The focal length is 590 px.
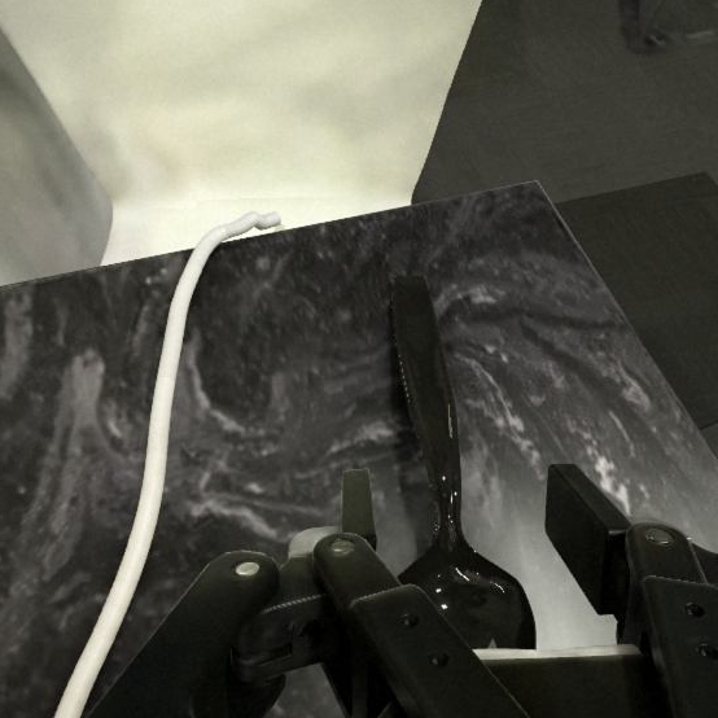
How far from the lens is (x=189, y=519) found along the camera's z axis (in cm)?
25.4

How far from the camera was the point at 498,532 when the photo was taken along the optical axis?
0.258 m

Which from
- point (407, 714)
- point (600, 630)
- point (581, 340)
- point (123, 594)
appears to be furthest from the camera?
point (581, 340)

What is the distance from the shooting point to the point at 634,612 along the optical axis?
0.346 feet

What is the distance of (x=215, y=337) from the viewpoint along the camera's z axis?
30.4cm

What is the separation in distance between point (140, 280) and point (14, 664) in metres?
0.188

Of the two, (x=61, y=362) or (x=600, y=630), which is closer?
(x=600, y=630)

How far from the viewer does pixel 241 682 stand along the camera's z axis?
112mm

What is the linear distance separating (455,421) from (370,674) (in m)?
0.174

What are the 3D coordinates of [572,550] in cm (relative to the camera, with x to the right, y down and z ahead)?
(5.3, 4.7, 14.6)

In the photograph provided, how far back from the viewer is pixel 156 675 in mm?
84

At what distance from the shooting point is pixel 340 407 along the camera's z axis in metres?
0.287

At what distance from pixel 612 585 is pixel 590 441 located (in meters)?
0.167

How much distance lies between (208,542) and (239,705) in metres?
0.150

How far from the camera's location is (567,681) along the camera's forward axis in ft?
0.280

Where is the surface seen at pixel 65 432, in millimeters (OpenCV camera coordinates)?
(-136, 34, 272)

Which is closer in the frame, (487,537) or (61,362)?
(487,537)

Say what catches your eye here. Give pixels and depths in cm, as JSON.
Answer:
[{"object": "black spoon", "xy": [464, 578], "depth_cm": 24.3}, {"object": "thick white power cable", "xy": [104, 634], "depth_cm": 21.1}]
